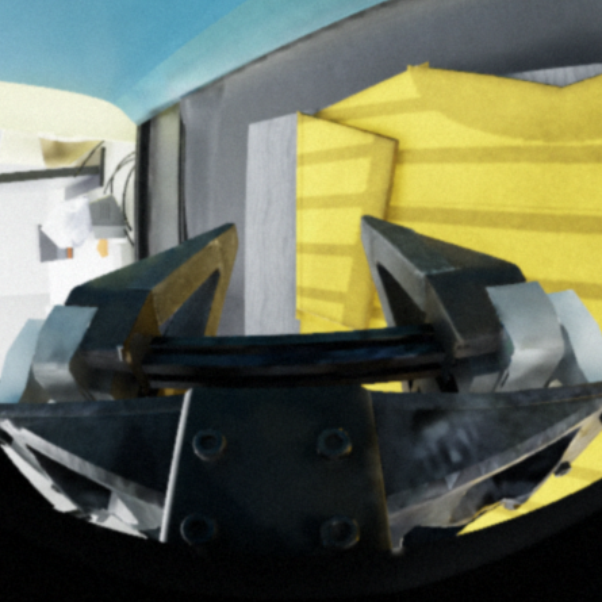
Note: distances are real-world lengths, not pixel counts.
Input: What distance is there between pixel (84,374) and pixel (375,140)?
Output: 168 millimetres.
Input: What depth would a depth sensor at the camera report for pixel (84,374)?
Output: 82 millimetres.
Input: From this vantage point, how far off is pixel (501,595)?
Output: 23 millimetres.
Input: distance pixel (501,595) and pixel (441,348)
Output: 67 millimetres.
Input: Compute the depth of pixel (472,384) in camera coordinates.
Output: 81 millimetres.
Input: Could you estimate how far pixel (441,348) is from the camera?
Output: 86 millimetres.
